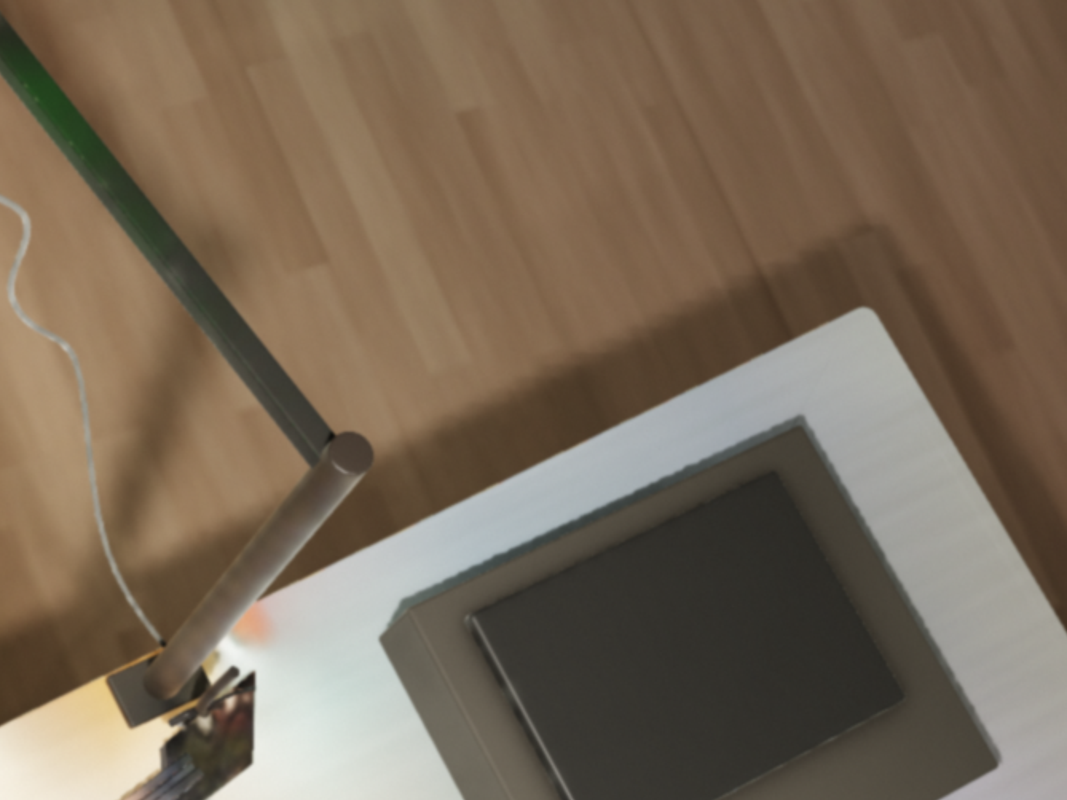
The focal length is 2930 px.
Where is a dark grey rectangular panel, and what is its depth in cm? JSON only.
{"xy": [594, 670], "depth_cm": 251.4}
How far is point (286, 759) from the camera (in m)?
2.519
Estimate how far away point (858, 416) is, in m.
2.824
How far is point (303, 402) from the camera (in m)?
2.028
